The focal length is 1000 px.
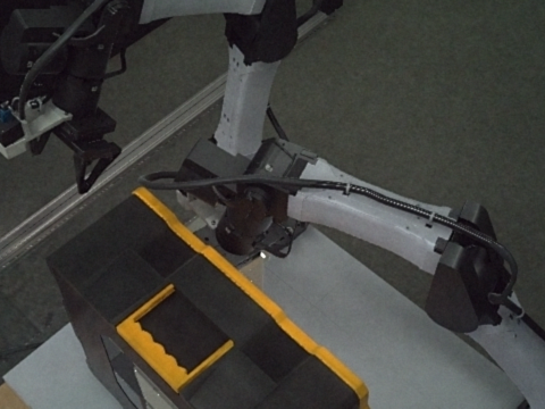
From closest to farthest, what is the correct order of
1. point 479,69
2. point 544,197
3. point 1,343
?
point 1,343 < point 544,197 < point 479,69

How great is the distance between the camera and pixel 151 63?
2.704 meters

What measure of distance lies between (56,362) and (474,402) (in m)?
0.599

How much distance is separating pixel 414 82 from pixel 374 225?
5.200ft

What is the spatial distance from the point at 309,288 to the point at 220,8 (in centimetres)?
47.7

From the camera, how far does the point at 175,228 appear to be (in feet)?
3.994

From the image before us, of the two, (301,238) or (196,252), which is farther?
(301,238)

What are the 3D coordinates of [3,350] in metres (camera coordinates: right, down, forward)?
(-0.590, 0.320, 2.195)

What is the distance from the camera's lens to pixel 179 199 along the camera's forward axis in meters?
1.325

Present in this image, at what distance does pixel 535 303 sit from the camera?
221.4cm

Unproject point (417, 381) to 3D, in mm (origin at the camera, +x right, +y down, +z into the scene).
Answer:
(204, 249, 1421)

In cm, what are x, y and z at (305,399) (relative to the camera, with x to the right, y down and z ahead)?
(3.6, 20.7, 106.9)

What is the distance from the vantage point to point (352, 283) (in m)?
1.521

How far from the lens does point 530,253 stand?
2.292 m

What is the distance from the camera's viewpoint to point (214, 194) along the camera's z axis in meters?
1.188

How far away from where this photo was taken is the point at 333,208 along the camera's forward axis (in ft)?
3.624

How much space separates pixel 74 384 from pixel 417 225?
61.3 centimetres

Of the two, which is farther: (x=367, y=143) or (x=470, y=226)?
(x=367, y=143)

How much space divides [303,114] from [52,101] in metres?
1.401

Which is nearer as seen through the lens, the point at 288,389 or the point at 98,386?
the point at 288,389

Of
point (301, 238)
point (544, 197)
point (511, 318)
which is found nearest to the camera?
point (511, 318)

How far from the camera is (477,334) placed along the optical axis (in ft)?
3.781

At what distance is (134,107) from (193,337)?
1.552 meters
